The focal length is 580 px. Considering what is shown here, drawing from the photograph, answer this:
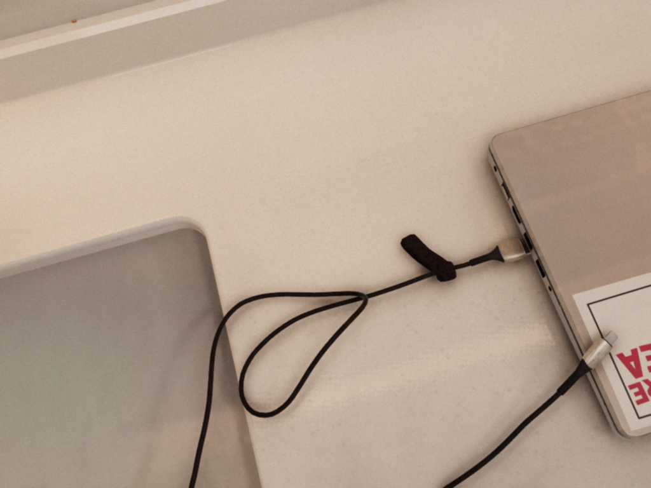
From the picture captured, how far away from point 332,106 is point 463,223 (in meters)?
0.145

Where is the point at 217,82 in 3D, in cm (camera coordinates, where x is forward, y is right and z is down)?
(49.0, -9.1, -13.7)

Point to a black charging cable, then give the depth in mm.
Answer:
(416, 244), 424 mm

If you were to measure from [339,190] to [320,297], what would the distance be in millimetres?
87

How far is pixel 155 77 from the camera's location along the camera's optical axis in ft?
1.625

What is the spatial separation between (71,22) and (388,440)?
15.55 inches

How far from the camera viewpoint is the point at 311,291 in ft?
1.382

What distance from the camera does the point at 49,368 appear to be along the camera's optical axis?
0.430 metres

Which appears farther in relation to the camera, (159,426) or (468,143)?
(468,143)

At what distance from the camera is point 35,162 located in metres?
0.472

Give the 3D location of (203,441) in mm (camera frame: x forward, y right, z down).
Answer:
(349, -74, 119)

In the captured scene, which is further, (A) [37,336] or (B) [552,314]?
(A) [37,336]

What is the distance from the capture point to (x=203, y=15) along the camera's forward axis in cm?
46.6

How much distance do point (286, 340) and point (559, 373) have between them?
0.188 metres

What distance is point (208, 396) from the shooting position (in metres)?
0.362

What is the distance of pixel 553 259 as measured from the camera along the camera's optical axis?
1.300 ft

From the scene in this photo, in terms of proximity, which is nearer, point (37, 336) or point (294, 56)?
point (37, 336)

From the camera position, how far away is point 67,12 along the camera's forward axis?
445mm
